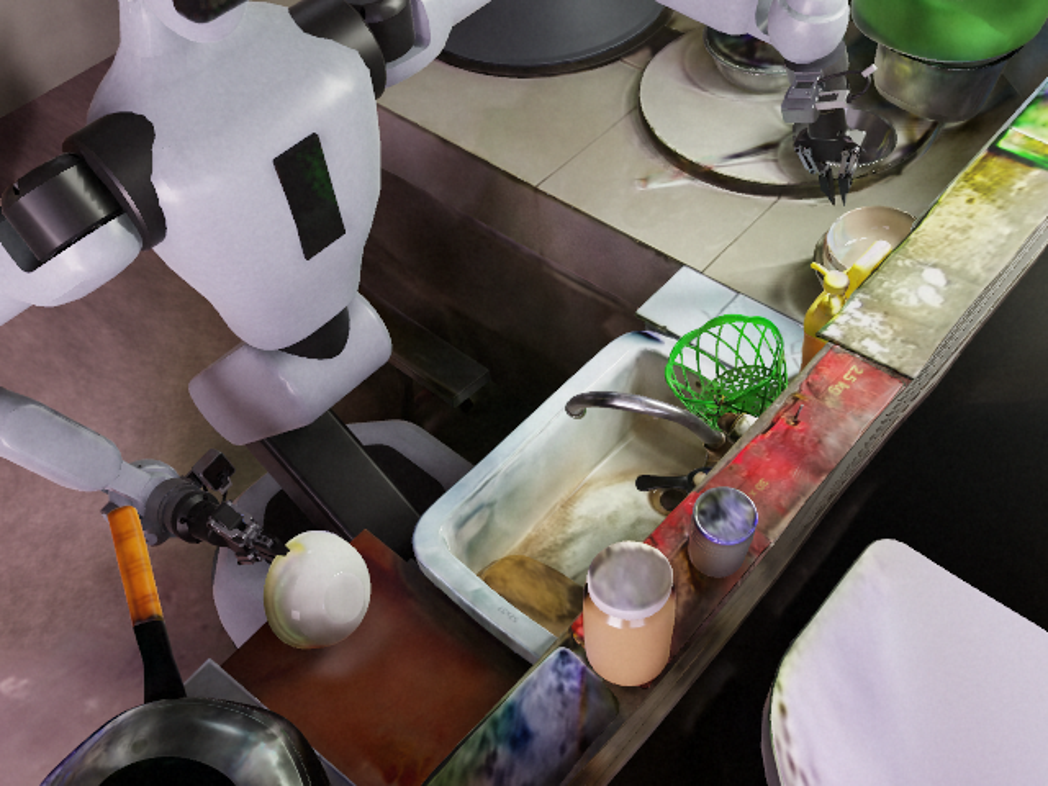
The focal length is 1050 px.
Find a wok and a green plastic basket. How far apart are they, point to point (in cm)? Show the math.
Wok: pixel (153, 624), depth ≈ 107.6 cm
Green plastic basket: pixel (739, 400), depth ≈ 123.8 cm
Difference across the image ≈ 67.6 cm
Depth difference = 123.8 − 107.6 = 16.2 cm
Straight-line distance = √(difference across the image² + depth difference²) = √(67.6² + 16.2²) = 69.5 cm
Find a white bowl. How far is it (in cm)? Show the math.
Position in the image: (295, 590)
Edges: (316, 530), (316, 648)
Size in pixels = 648 − 530 = 118 px
True size ≈ 14.0 cm
Distance from the camera = focal length × true size ÷ size in pixels = 1050 × 14.0 ÷ 118 = 124.6 cm
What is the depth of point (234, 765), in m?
1.010
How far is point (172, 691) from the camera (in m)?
1.068
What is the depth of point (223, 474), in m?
1.433
